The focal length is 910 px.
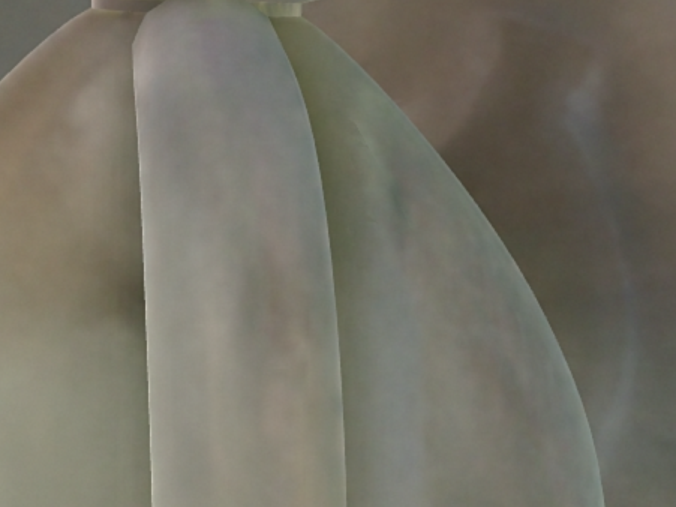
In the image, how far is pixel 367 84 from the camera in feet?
0.465

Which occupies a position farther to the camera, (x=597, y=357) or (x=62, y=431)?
(x=597, y=357)

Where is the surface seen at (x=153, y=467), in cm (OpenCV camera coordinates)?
(-2.1, 2.4, 10.0)

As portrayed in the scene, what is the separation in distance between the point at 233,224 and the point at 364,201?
37 mm

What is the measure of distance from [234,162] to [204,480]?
0.115 ft

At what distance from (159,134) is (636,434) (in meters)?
0.285

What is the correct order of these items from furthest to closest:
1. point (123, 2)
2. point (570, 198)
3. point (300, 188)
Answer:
point (570, 198), point (123, 2), point (300, 188)

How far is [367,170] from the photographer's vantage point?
0.134 metres

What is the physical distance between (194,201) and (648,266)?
261 mm

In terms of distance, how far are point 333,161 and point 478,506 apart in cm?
5.5

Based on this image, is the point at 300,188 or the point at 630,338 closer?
the point at 300,188

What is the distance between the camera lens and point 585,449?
0.478 feet

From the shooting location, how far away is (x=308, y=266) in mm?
103

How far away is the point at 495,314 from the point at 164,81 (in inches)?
2.36

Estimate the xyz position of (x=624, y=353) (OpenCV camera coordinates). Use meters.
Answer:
(0.105, 0.037, 0.342)

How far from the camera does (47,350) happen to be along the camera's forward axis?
0.396ft

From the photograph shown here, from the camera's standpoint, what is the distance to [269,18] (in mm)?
133

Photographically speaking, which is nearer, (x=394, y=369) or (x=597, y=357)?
(x=394, y=369)

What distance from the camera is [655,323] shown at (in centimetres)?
33.3

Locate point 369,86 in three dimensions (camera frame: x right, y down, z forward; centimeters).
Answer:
(0.5, -2.6, 14.2)

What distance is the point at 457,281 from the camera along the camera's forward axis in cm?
13.5

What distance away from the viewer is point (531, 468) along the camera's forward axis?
13.6 centimetres

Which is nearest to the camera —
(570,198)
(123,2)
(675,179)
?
(123,2)
